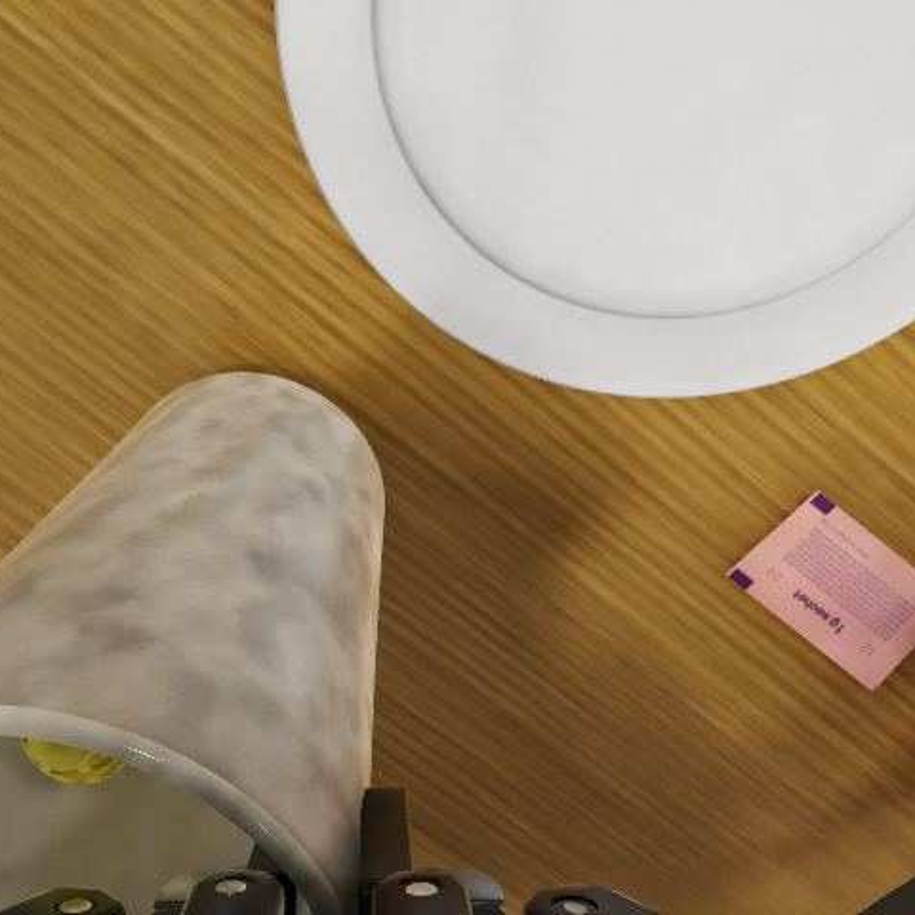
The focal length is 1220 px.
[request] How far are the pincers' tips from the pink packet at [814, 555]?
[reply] About 18.8 centimetres
